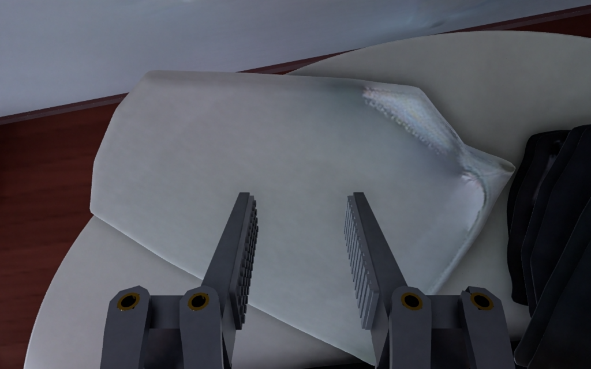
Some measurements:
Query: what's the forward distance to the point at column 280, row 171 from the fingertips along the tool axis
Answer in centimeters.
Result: 5.8
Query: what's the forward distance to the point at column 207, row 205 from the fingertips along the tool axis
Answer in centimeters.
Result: 5.1
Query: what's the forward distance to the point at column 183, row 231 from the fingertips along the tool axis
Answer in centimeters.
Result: 4.6
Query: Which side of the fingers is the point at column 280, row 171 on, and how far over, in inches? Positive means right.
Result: -0.5
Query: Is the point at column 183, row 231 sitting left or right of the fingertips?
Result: left
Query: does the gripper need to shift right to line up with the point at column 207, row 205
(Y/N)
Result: N
